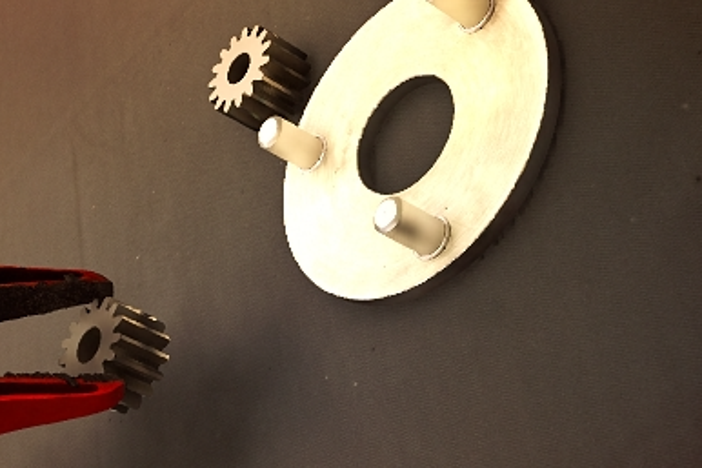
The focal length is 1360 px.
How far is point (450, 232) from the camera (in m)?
0.496
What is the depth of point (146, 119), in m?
0.710
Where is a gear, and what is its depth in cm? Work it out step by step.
Pixel: (257, 73)
Endpoints: (238, 121), (282, 38)
Apparent span = sqrt((282 - 238)^2 + (121 - 38)^2) = 94 px
True span: about 4.2 cm
Distance = focal length * true span / apparent span = 1360 * 4.2 / 94 = 60.8 cm
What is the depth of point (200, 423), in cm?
58.9
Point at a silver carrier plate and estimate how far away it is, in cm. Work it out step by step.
Pixel: (320, 206)
Endpoints: (297, 261), (547, 19)
Apparent span = sqrt((547 - 297)^2 + (261 - 19)^2) = 348 px
True span: about 13.7 cm
Distance = focal length * true span / apparent span = 1360 * 13.7 / 348 = 53.5 cm
